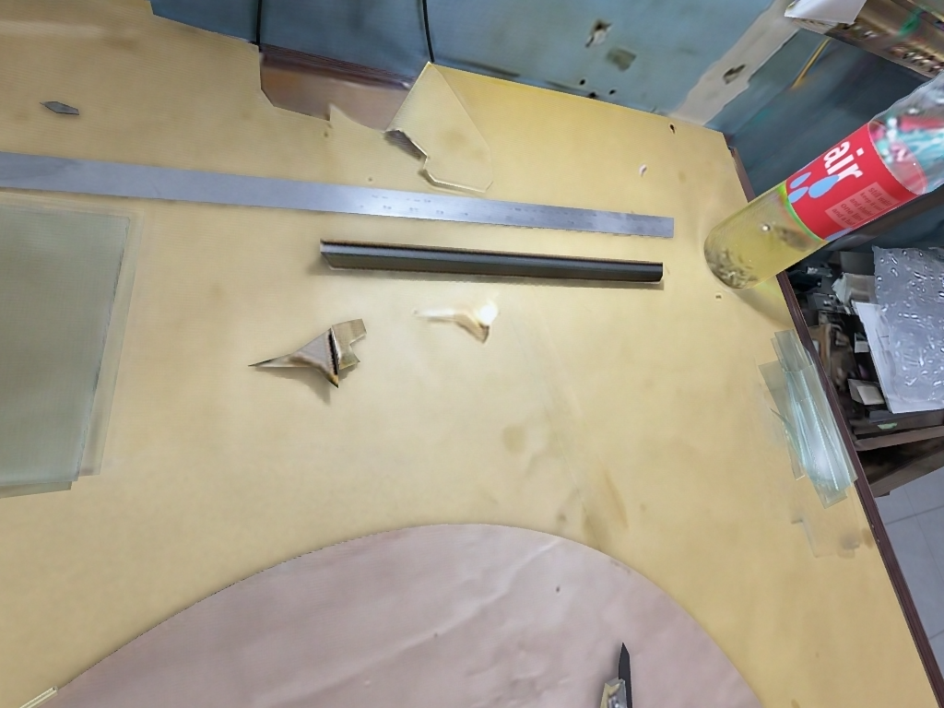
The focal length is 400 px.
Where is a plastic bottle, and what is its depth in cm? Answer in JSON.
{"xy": [892, 173], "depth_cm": 33.9}
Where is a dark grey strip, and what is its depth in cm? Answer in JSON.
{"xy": [372, 253], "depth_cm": 32.9}
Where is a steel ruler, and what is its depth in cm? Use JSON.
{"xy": [229, 186], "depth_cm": 32.1}
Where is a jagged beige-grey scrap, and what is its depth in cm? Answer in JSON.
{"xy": [309, 353], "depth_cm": 29.8}
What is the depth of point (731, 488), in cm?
40.9
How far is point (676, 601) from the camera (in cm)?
35.0
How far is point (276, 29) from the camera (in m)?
0.398
